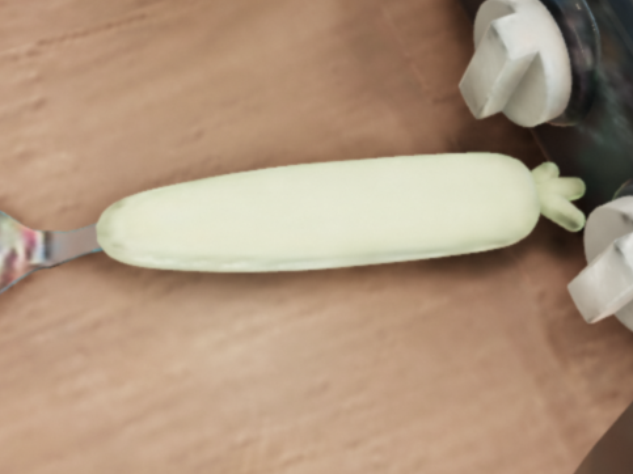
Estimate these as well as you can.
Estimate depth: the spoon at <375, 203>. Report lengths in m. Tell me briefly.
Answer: Depth: 0.205 m.
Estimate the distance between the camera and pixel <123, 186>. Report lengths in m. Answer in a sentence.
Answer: It's 0.217 m away.
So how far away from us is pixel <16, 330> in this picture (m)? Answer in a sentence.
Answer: It's 0.203 m away.
